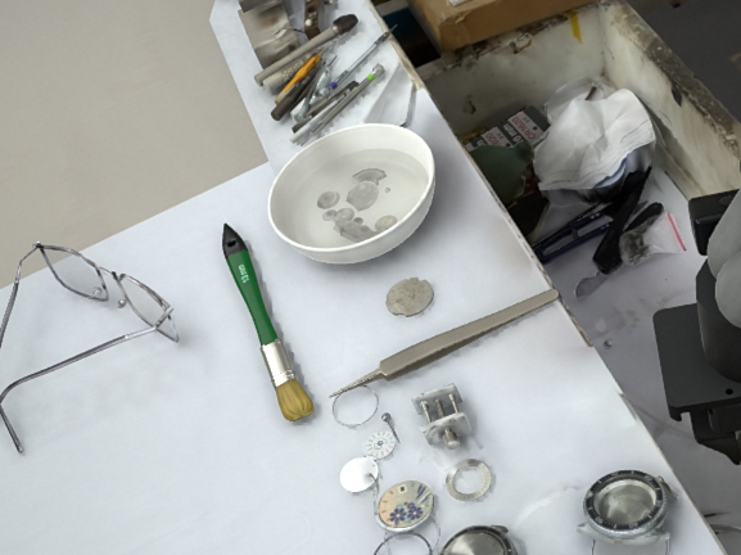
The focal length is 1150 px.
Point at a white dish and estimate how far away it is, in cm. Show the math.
Position in the image: (326, 212)
Opposite edges: (276, 233), (432, 155)
Apparent span = √((432 - 276)² + (233 - 155)²) = 174 px
Actual span ≈ 10.4 cm
Distance = focal length · actual span / apparent span = 1150 · 10.4 / 174 = 68.7 cm
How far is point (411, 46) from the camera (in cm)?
98.9
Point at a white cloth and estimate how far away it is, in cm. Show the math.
Position in the image: (591, 143)
Opposite edges: (541, 191), (643, 106)
Apparent span = √((643 - 541)² + (191 - 106)²) = 133 px
Actual span ≈ 10.3 cm
Distance = focal length · actual span / apparent span = 1150 · 10.3 / 133 = 89.1 cm
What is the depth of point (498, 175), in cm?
88.7
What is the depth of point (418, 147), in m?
0.704
